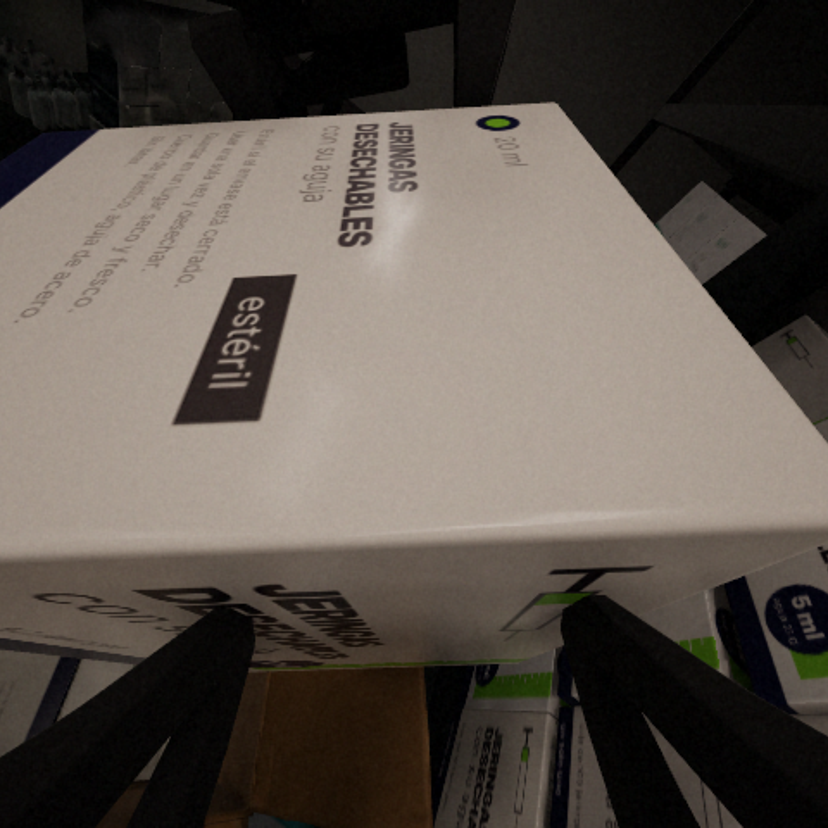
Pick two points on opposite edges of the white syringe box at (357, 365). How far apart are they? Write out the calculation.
Physical size ~ 19.2 cm
Edge pixels: (343, 115), (375, 667)
Apparent size = sqrt((375 - 343)**2 + (667 - 115)**2) = 553 px
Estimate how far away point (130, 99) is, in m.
1.323
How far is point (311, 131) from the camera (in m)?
0.123
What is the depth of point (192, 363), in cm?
6.2
